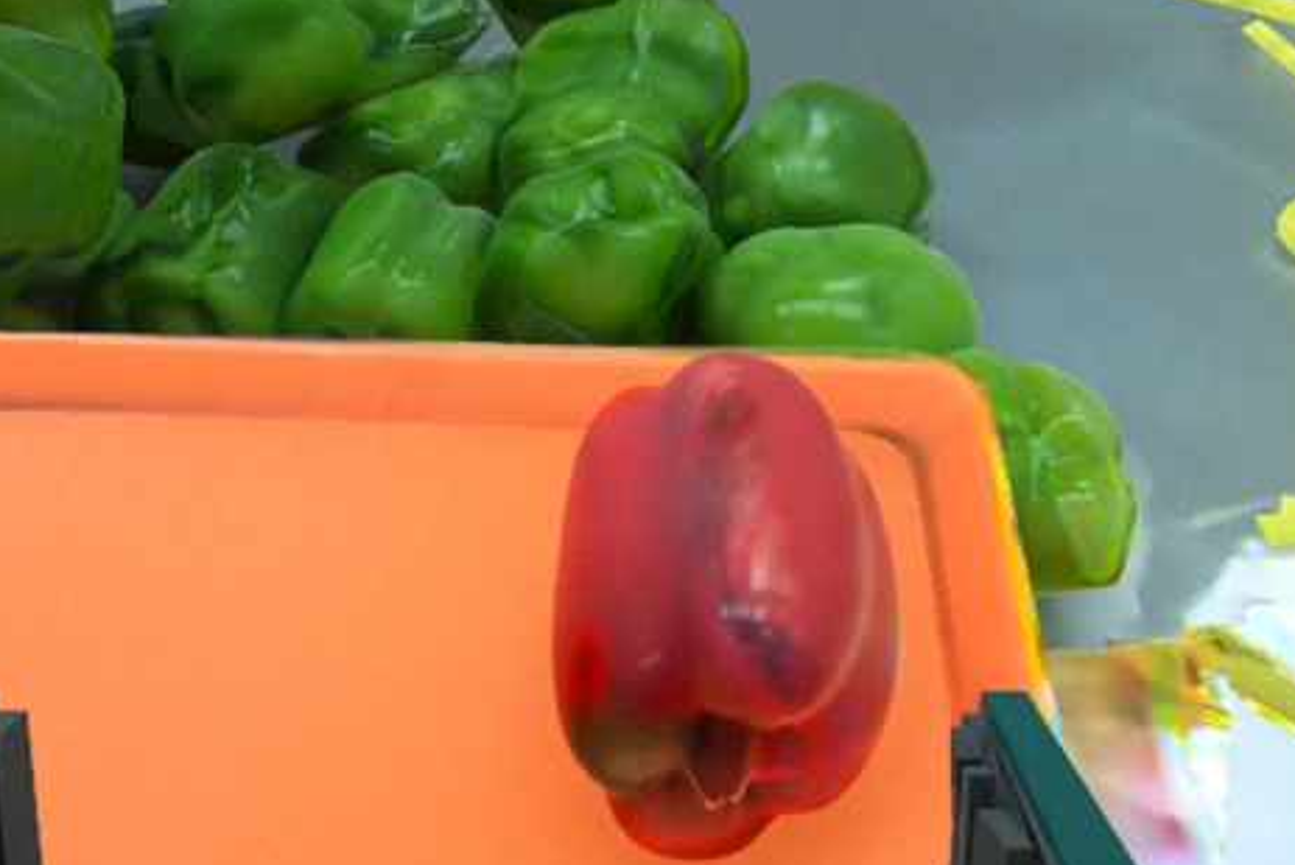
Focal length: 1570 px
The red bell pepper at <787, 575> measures 62 millimetres across.
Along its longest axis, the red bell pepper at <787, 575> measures 93 millimetres.
